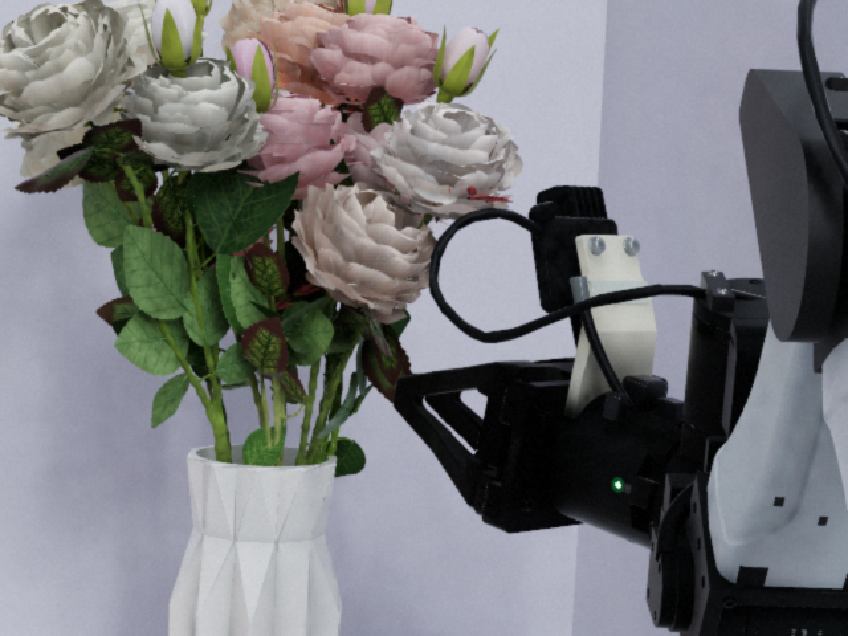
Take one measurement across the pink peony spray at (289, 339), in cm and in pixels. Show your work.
Actual size ≈ 4.3 cm
Opposite edges: (242, 348), (333, 331)
Size in the image = √((333 − 242)² + (348 − 331)²) = 93 px
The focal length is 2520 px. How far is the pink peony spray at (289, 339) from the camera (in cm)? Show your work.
Distance = focal length × actual size / size in the image = 2520 × 4.3 / 93 = 116.5 cm
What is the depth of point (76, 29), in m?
1.079
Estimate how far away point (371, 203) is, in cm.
112.1
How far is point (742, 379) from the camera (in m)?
0.976
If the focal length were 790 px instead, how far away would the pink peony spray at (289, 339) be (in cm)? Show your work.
Distance = focal length × actual size / size in the image = 790 × 4.3 / 93 = 36.5 cm
